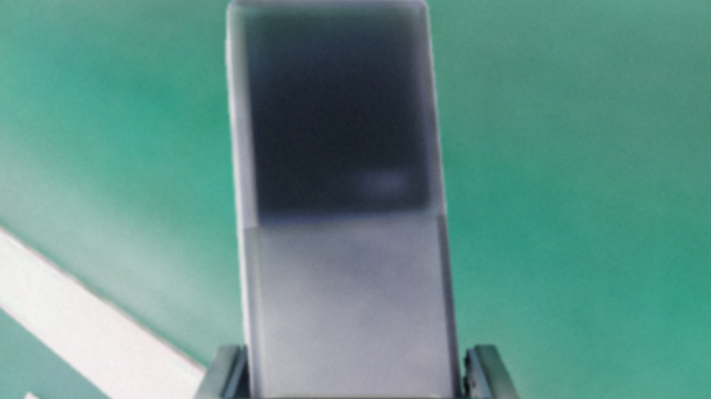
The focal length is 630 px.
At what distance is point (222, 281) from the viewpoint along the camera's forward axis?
0.357 metres

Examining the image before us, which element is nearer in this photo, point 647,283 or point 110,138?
point 647,283

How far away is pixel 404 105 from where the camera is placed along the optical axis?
0.545 ft

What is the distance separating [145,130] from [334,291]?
311 millimetres

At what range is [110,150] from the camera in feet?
1.430

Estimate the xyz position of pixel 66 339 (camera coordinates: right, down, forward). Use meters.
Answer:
(-0.172, 0.083, 0.377)

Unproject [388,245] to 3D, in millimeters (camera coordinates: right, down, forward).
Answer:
(8, 12, 162)

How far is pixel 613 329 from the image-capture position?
0.263 m

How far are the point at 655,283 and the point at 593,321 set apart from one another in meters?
0.030

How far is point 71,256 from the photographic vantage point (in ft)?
1.365

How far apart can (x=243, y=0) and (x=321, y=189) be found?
0.169ft

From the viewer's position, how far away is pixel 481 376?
15.8 cm

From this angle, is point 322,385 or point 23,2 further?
point 23,2

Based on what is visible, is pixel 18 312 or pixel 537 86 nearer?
pixel 537 86

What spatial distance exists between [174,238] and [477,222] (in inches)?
7.32

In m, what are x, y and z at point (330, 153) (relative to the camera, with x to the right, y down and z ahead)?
(-0.006, -0.012, 0.161)

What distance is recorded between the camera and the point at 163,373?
33.8 centimetres

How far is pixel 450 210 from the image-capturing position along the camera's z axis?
0.313 m

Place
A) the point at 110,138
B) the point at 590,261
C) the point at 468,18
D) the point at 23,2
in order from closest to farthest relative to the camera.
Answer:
the point at 590,261 < the point at 468,18 < the point at 110,138 < the point at 23,2

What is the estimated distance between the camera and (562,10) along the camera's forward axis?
1.066 ft

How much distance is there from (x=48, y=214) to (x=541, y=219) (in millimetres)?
334

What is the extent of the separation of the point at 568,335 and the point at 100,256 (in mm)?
288

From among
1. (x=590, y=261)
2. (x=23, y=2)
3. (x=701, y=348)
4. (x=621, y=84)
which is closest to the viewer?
(x=701, y=348)
